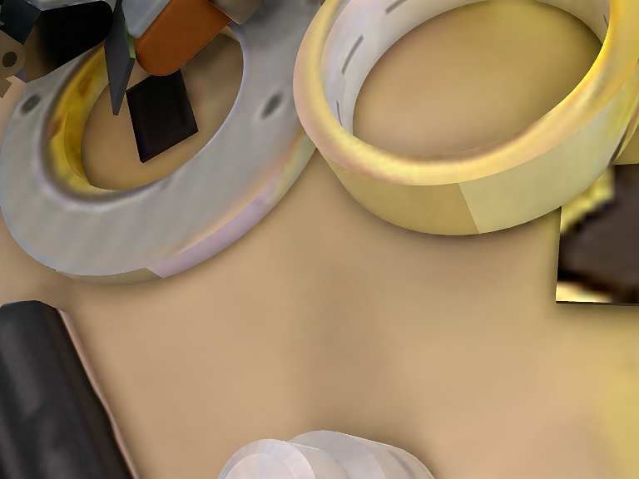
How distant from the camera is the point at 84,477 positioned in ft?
0.515

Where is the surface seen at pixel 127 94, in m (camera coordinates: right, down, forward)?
(-0.074, -0.056, 0.240)

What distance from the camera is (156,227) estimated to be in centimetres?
19.5

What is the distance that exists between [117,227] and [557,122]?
135mm

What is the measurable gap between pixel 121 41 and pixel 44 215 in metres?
0.066

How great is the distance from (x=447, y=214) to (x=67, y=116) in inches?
6.20

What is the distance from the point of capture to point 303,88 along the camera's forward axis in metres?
0.172

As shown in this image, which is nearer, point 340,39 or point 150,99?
point 340,39

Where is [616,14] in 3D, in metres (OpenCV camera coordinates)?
(0.068, -0.051, 0.143)

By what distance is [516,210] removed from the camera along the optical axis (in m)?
0.151

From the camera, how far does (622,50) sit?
0.452ft

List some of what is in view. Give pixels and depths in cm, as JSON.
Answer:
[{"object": "yellow tape roll", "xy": [340, 39], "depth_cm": 18.4}]

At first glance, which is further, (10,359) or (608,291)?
(10,359)

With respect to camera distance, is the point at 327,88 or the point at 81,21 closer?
the point at 327,88

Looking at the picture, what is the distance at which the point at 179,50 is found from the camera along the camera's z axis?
0.652 feet

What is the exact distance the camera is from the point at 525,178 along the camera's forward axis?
0.140m

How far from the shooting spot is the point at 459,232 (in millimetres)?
161

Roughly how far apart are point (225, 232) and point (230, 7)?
6.8 cm
